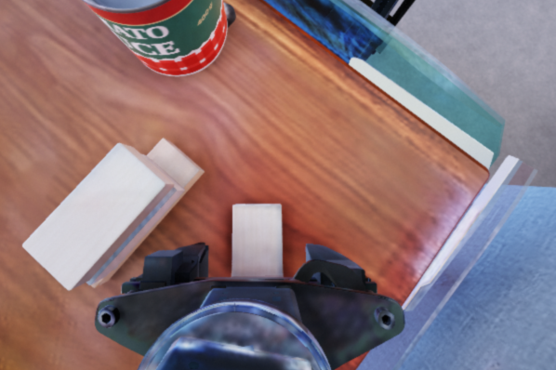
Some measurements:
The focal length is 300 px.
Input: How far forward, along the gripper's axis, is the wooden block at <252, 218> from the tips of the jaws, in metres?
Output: The wooden block at <252, 218> is 0.011 metres ahead.
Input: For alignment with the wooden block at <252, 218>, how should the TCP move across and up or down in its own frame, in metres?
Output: Move the gripper 0.004 metres left and 0.026 metres up.
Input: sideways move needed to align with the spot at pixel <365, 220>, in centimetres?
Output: Roughly 6.8 centimetres right.
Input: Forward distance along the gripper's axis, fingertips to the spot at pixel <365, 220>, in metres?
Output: Estimated 0.025 metres.
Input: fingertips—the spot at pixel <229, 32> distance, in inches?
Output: Roughly 6.1 inches.
